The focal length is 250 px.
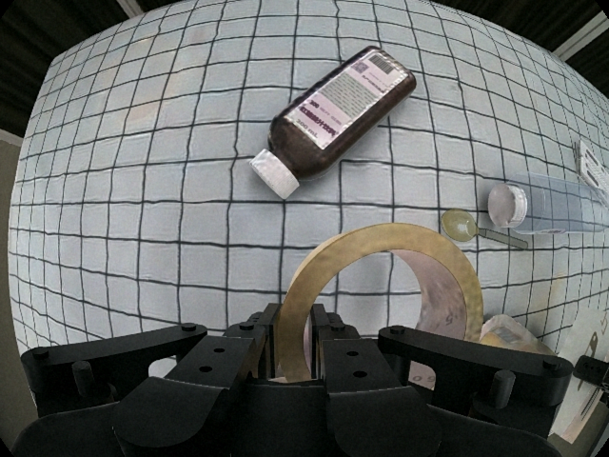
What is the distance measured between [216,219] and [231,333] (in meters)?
0.159

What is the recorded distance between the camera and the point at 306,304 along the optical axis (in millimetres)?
96

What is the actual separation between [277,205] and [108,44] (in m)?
0.377

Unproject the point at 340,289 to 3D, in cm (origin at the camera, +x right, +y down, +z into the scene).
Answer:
(3.0, 5.2, 20.8)

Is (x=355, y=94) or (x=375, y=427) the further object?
(x=355, y=94)

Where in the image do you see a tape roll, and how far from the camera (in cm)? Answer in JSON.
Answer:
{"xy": [459, 294], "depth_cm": 9.9}

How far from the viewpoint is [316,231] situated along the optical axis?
211 millimetres

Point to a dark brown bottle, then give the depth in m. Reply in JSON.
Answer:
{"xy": [301, 128], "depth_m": 0.180}

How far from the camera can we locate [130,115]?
0.223 meters

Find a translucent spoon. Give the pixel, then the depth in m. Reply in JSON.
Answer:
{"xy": [448, 220], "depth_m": 0.210}

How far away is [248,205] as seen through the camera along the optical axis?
0.705ft

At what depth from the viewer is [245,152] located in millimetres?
218

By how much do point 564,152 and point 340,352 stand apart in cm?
43.3

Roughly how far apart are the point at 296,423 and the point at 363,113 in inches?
7.73

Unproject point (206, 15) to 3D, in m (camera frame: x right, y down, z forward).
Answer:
(-0.125, -0.270, 0.226)

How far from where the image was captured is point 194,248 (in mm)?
213

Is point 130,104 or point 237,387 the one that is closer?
point 237,387

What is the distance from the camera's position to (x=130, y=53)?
22.9cm

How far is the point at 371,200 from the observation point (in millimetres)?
211
